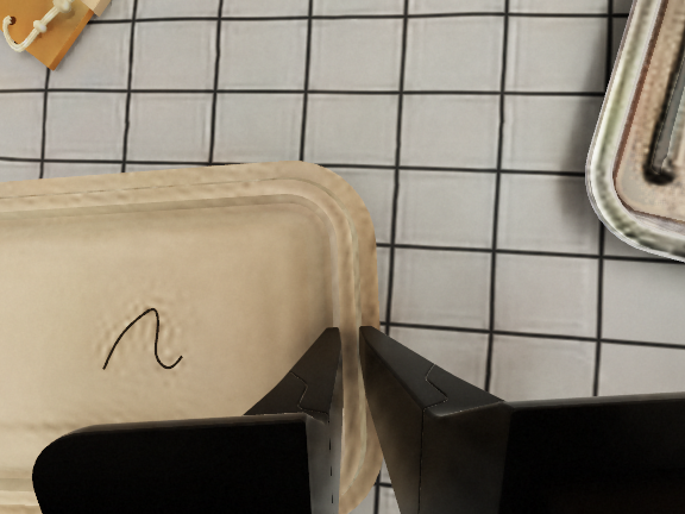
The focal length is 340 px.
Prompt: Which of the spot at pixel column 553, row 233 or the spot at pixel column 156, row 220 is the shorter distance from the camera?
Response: spot at pixel column 156, row 220

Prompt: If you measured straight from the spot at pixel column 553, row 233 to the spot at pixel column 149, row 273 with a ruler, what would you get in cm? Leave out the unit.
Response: 17.3

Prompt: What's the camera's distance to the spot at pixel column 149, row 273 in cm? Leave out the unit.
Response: 11.0

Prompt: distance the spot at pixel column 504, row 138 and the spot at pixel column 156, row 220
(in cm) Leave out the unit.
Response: 15.7

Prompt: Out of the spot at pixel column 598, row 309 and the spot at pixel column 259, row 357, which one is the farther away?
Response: spot at pixel column 598, row 309

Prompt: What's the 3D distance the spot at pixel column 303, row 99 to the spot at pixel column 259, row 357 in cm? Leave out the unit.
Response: 12.9

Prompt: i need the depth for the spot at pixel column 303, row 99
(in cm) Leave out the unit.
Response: 17.0

